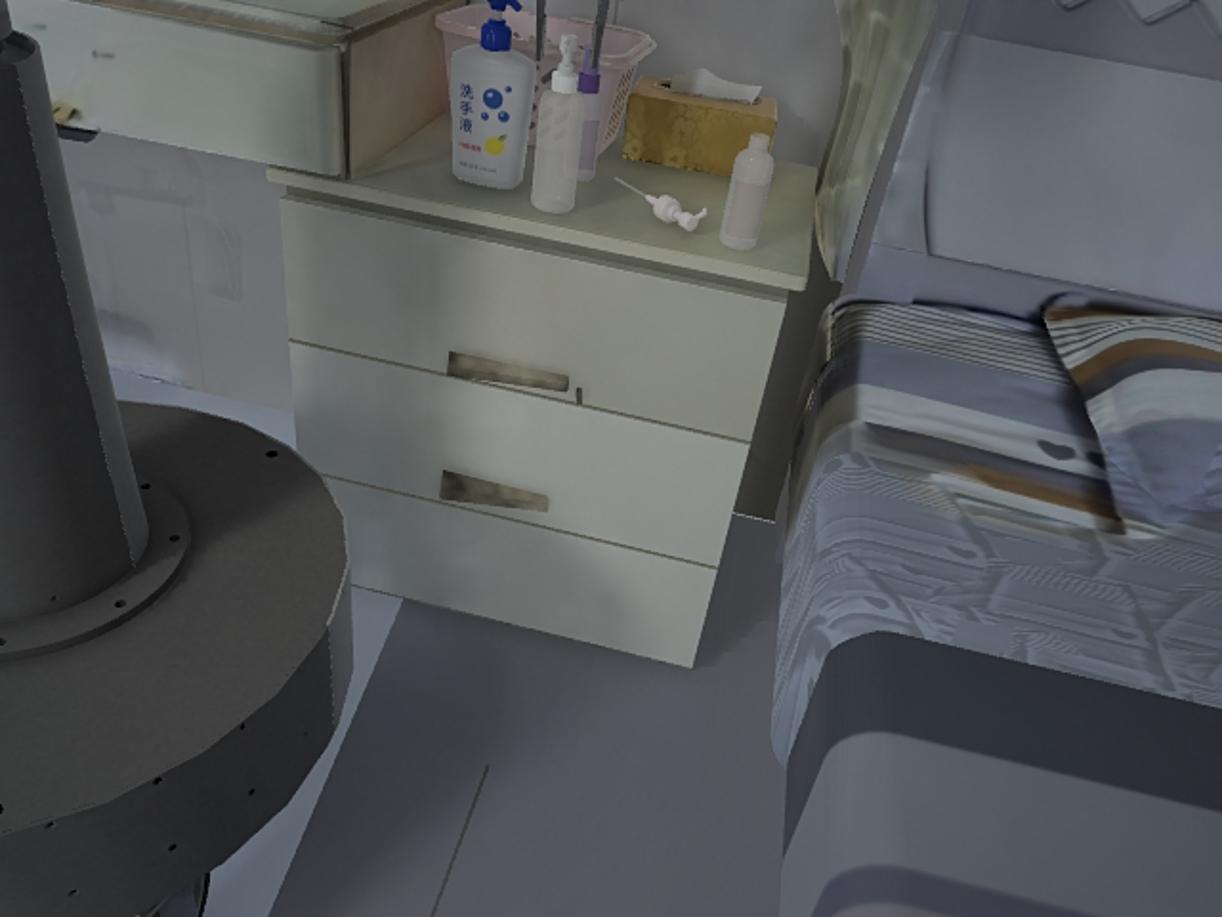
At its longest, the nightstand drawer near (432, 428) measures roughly 54.8 centimetres.
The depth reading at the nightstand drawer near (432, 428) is 113.4 centimetres.
